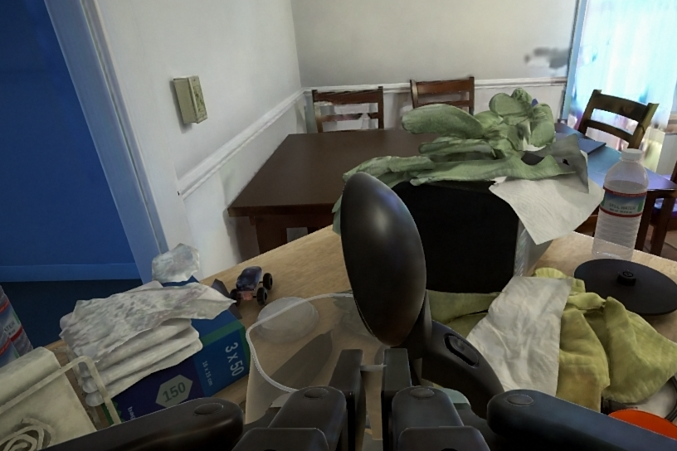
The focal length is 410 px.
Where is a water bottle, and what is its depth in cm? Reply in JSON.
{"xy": [612, 226], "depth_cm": 67.2}
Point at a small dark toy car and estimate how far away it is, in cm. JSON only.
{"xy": [250, 278], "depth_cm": 63.8}
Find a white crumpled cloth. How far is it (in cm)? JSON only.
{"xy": [140, 318], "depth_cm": 42.2}
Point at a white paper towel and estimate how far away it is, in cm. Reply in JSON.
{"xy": [557, 212], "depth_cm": 50.7}
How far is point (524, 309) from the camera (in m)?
0.462
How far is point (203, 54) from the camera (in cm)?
127.9
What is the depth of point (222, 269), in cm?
135.8
